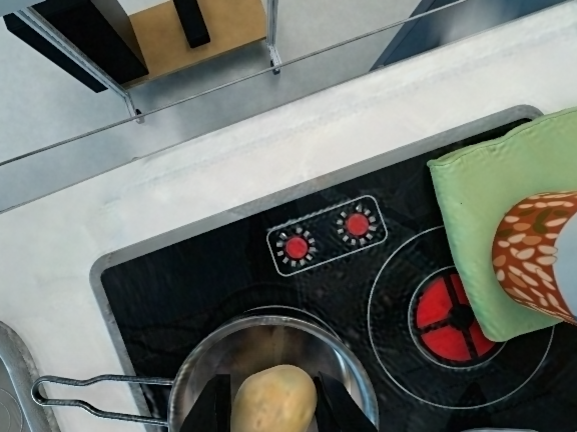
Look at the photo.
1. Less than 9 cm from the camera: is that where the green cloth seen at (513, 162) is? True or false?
False
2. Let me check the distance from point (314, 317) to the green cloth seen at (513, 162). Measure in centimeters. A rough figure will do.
Approx. 14 cm
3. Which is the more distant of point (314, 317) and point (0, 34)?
Point (0, 34)
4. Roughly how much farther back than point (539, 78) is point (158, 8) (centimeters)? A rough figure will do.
Approx. 54 cm
